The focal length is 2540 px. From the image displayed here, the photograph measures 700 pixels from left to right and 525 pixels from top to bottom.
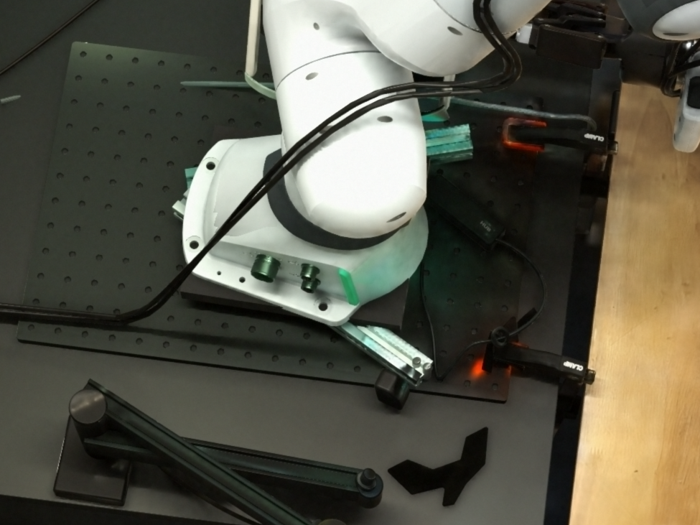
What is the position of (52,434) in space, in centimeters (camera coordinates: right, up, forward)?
(-27.2, -15.7, 232.2)

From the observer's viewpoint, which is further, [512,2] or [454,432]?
[454,432]

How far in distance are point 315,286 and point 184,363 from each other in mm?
156

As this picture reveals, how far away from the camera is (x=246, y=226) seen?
2251 millimetres

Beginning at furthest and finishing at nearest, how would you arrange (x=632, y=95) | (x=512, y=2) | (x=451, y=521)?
(x=632, y=95), (x=451, y=521), (x=512, y=2)

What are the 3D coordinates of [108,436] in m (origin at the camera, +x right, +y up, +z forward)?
(-0.213, -0.153, 2.233)

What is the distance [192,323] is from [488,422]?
0.944 ft

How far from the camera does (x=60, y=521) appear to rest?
3.06 metres

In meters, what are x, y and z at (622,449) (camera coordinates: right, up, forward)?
(0.248, -0.170, 2.314)

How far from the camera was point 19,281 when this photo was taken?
2373mm

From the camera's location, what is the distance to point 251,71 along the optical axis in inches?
90.35

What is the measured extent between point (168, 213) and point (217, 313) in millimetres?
110

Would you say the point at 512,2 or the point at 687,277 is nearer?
the point at 512,2

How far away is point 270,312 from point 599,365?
0.31m

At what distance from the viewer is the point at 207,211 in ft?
7.53

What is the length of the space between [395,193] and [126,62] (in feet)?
1.84

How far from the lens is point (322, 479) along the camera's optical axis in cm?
221.4

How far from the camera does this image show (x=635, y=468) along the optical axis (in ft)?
7.57

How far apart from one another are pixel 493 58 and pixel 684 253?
0.868 ft

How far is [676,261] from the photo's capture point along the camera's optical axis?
237.7cm

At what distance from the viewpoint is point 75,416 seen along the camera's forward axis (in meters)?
2.20

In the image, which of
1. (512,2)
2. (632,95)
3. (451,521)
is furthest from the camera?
(632,95)

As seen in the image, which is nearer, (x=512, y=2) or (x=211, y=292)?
(x=512, y=2)
